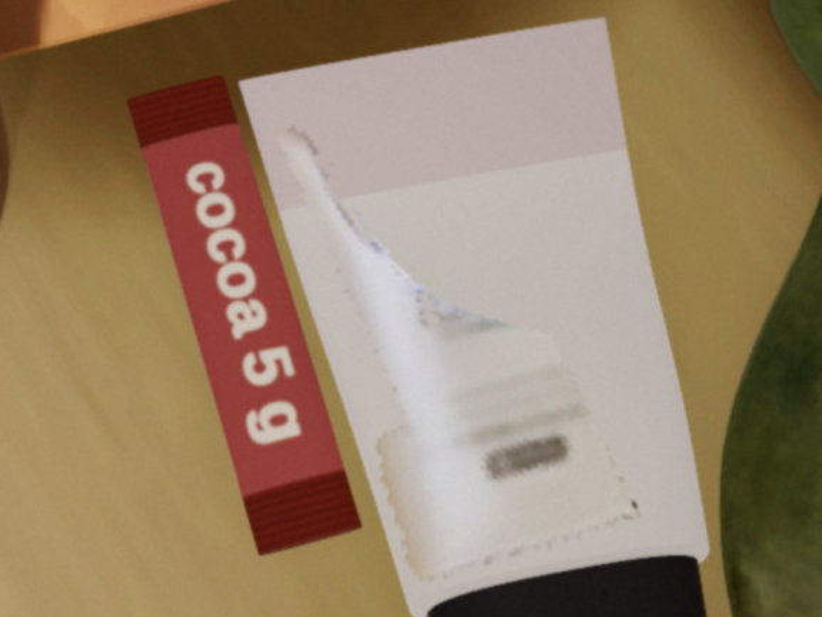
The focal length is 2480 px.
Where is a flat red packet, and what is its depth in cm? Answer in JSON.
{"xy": [256, 317], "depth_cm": 41.4}
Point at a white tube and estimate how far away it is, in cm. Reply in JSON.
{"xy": [522, 433], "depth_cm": 38.7}
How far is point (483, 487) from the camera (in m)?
0.383
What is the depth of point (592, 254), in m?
0.415
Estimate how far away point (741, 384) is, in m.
0.409
